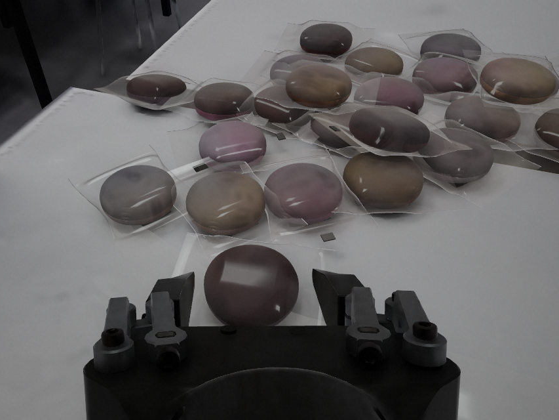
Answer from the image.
How far does the hand need to go straight ahead to be even with the grey wrapped disc located at column 144, row 207, in centimeters? Use a full sentence.
=> Counting only the direction the gripper points, the grey wrapped disc located at column 144, row 207 is ahead of the jaw tips by 3.5 centimeters.
I need to center on the grey wrapped disc located at column 144, row 207. Shift left or right? Use a full sentence.
=> In this image, the grey wrapped disc located at column 144, row 207 sits on the gripper's left.
To center the yellowish wrapped disc located at column 527, row 84 on the gripper's axis, what sideways and vertical motion is required, in centimeters? Use a full sentence.
=> The lateral and vertical move bringing the gripper in line with the yellowish wrapped disc located at column 527, row 84 is 17.4 centimeters to the right and 10.0 centimeters up.
Looking at the image, is point column 496, row 206 situated on the gripper's left or right? Use a full sentence.
=> Relative to the gripper, point column 496, row 206 is on the right.
What's the lateral misalignment of point column 496, row 254 relative to the jaws, in centimeters? Use a full sentence.
=> For the fingers to line up with point column 496, row 254, the hand should shift 12.9 centimeters to the right.
Point column 480, row 14 is the target. How far do I shift sideways and vertically to align, in centimeters? Use a full sentence.
=> To line the gripper up with point column 480, row 14, it should move 22.8 centimeters to the right and 18.4 centimeters up.
How far forward, along the gripper's axis, is the yellowish wrapped disc located at column 527, row 84 from the tips of the jaws, in centimeters? Use a full sentence.
=> The gripper's remaining advance to be level with the yellowish wrapped disc located at column 527, row 84 is 8.7 centimeters.
Up or down in the image to point at the grey wrapped disc located at column 144, row 207? Use a full sentence.
=> To aim directly at the grey wrapped disc located at column 144, row 207, the end effector must shift, in its own camera frame, up.
